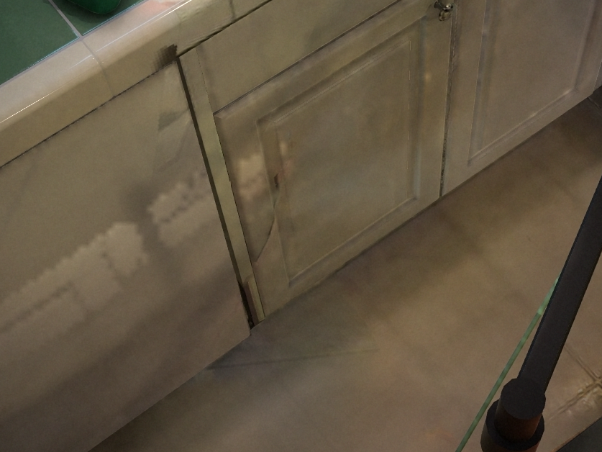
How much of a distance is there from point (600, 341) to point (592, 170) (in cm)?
37.1

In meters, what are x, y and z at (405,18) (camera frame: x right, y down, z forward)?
(0.142, -0.283, 1.370)

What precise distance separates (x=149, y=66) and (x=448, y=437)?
96.6cm

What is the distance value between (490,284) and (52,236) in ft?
3.13

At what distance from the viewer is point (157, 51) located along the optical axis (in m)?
1.09

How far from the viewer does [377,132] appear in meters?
1.55

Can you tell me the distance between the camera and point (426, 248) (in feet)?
6.42

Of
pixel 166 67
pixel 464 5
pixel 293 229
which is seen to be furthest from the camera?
pixel 293 229

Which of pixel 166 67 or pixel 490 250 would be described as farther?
pixel 490 250

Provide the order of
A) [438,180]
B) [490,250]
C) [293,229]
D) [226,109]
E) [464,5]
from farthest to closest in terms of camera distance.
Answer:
1. [490,250]
2. [438,180]
3. [293,229]
4. [464,5]
5. [226,109]

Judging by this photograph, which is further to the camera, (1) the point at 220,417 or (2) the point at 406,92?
(1) the point at 220,417

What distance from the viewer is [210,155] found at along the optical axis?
1320 millimetres

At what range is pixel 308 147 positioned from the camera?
145.7 centimetres

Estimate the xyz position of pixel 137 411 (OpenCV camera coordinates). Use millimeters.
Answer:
(-282, 319, 1733)

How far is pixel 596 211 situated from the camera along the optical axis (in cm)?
75.5

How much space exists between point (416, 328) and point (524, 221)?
0.32m

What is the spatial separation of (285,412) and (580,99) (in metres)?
0.83

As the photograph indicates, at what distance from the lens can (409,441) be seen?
1772 mm

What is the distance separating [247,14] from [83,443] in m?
0.87

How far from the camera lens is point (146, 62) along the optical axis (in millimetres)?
1089

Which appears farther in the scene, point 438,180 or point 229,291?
point 438,180

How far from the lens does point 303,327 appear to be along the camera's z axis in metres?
1.90

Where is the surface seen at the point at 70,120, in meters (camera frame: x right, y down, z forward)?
(-0.247, -0.113, 1.078)
